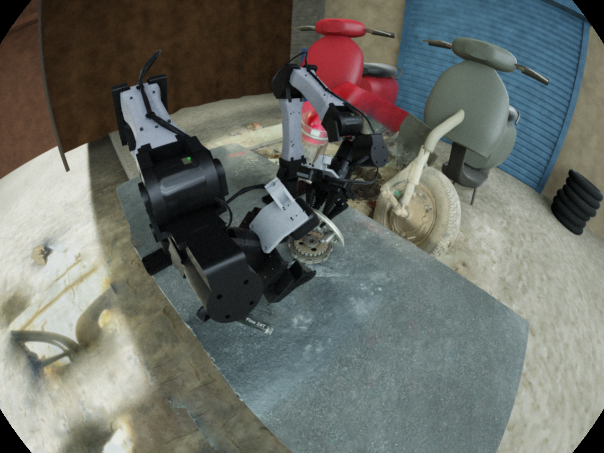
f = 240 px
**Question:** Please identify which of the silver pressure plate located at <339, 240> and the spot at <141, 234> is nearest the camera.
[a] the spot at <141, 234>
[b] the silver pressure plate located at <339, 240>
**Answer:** [b] the silver pressure plate located at <339, 240>

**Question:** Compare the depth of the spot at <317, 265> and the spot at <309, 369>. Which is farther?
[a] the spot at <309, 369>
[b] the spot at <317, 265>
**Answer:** [b] the spot at <317, 265>

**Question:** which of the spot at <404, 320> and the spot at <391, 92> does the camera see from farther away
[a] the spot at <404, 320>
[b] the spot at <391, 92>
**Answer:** [b] the spot at <391, 92>

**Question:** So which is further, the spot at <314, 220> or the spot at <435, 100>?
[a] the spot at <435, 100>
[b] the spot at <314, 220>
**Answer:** [a] the spot at <435, 100>

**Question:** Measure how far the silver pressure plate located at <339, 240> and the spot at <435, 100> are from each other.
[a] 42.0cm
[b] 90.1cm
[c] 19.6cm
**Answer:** [b] 90.1cm

